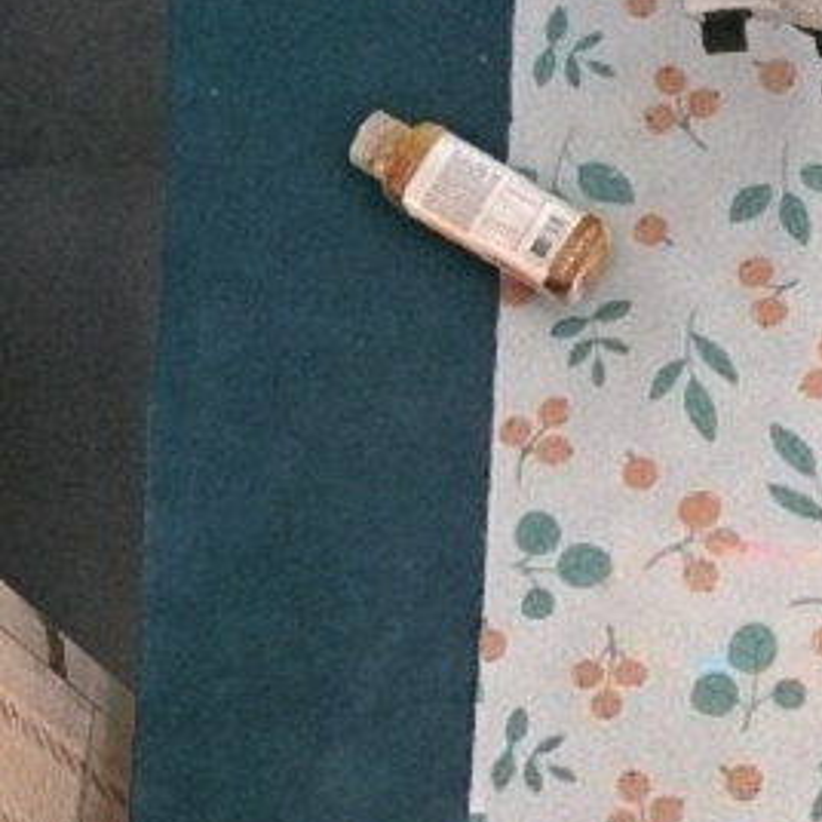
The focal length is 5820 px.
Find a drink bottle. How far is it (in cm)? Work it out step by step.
Position in the image: (535, 231)
Opposite edges: (377, 141), (597, 272)
Size in the image = √((597 - 377)² + (272 - 141)²) = 256 px
Physical size ≈ 17.2 cm
Distance = focal length · physical size / size in the image = 5820 · 17.2 / 256 = 391.0 cm
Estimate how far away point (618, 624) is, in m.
3.912
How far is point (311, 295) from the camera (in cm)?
396.7
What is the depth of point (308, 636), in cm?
392.6
